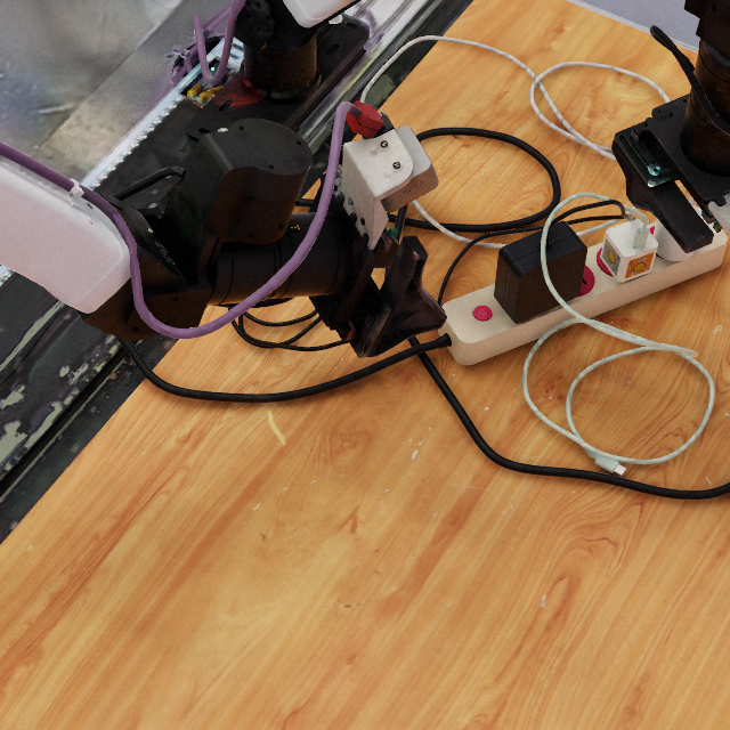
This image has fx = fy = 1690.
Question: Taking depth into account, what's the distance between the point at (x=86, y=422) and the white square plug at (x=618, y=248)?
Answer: 0.43 meters

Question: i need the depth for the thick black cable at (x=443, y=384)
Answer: 1.30 meters

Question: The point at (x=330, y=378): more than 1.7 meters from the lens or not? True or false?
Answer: False

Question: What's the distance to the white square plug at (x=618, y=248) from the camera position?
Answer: 1.31 meters

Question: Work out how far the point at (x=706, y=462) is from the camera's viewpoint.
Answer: 1.27 meters

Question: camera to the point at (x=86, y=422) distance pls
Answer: 1.29 meters

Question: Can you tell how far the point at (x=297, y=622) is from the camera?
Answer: 1.18 meters

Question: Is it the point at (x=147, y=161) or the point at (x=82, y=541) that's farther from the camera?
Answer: The point at (x=147, y=161)

